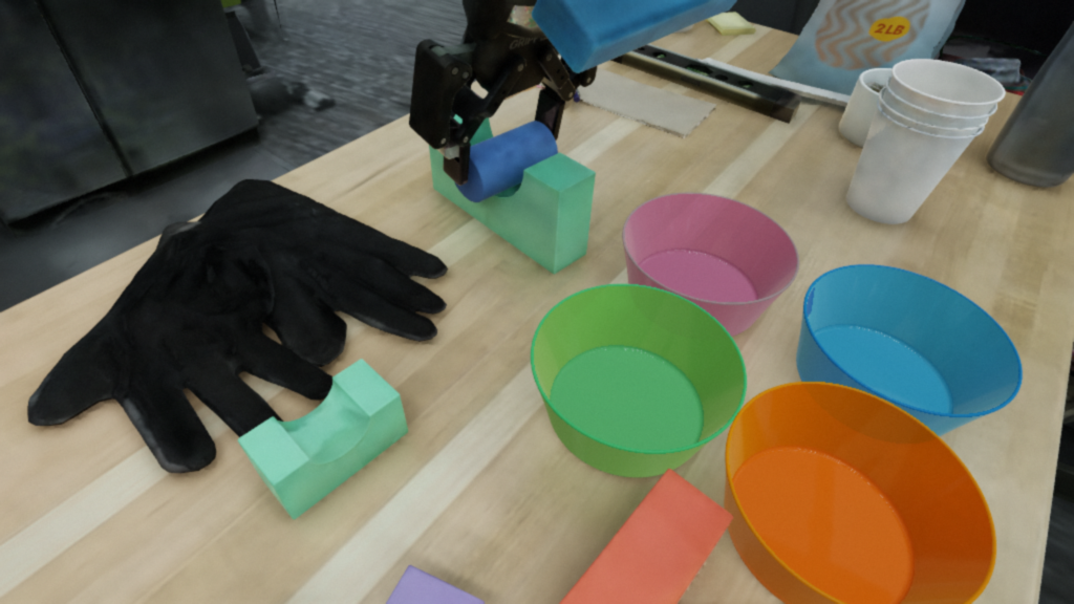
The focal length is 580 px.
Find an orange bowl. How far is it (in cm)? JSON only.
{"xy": [829, 493], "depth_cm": 31.9}
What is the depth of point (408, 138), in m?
0.574
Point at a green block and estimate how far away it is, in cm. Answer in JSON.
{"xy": [298, 455], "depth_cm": 28.5}
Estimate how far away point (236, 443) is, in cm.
33.1
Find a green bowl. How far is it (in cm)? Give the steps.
Location: (632, 365)
Edges: (556, 435), (708, 312)
Apparent size = √((708 − 556)² + (435 − 312)²) = 196 px
Physical size ≈ 11.9 cm
Distance from the camera = focal length × physical size ÷ apparent size = 580 × 11.9 ÷ 196 = 35.2 cm
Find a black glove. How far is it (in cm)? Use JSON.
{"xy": [378, 265], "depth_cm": 41.6}
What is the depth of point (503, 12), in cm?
32.4
